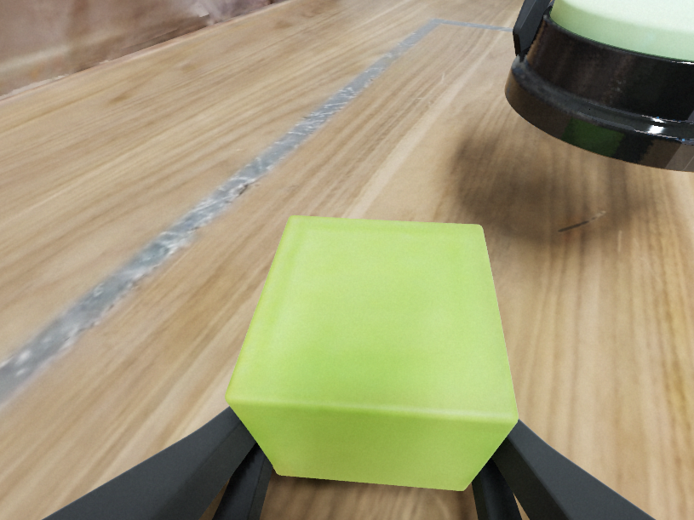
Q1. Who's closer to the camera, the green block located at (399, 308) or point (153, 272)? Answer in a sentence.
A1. The green block located at (399, 308) is closest.

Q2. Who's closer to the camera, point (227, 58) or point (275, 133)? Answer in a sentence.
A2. Point (275, 133) is closest.

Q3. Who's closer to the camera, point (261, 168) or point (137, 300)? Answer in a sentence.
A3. Point (137, 300) is closest.

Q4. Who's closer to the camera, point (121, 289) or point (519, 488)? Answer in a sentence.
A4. Point (519, 488) is closest.

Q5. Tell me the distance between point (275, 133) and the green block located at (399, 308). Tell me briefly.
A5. Around 9.3 in.

